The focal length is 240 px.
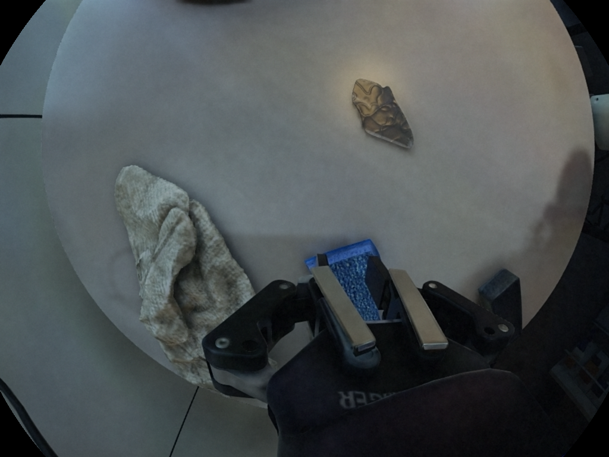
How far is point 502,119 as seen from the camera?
17.7 centimetres

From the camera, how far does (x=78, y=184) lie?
0.668ft

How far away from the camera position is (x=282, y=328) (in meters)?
0.115

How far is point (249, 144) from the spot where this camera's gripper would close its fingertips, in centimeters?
13.0

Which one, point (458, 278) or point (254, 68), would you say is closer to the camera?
point (254, 68)

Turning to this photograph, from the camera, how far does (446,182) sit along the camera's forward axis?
199 millimetres

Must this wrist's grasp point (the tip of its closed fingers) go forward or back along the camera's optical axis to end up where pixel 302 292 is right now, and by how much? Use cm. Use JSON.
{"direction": "back", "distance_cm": 4.9}

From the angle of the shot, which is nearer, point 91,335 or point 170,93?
point 170,93

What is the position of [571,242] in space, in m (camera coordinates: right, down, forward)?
(0.446, 0.023, 0.213)

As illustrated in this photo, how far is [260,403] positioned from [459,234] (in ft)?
1.177

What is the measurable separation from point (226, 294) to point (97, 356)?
504 millimetres

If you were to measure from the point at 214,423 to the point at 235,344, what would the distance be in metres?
0.908

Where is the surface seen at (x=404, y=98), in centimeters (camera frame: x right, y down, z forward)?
(9.0, -11.7, 17.9)

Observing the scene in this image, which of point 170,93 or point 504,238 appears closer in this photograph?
point 170,93

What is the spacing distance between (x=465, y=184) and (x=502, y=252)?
11.0 cm

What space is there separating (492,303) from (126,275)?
43.7cm

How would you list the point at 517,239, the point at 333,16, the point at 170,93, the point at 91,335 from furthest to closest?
1. the point at 91,335
2. the point at 517,239
3. the point at 170,93
4. the point at 333,16

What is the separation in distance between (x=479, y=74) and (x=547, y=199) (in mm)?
191

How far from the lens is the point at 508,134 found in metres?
0.181

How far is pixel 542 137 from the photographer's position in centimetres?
17.6

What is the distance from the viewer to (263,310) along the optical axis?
0.305ft

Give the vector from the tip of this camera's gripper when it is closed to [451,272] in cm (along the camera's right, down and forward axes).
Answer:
(13.2, 2.0, 5.7)

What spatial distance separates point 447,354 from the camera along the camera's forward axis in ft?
0.226

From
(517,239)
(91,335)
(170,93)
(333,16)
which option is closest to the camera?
(333,16)

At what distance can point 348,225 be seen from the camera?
21.3cm

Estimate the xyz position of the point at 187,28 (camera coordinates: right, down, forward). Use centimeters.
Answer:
(-11.9, -20.1, 15.9)

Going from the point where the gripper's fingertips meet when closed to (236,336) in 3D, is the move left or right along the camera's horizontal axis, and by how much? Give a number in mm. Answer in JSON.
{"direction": "left", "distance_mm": 54}
